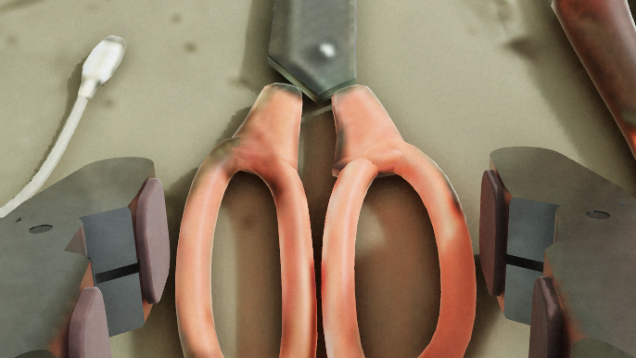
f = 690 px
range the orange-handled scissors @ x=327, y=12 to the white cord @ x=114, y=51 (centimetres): 8.2
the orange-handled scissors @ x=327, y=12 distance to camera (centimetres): 26.4
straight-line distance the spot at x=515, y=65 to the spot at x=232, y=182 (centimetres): 11.4
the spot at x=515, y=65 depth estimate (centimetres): 25.9
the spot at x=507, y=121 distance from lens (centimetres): 24.7
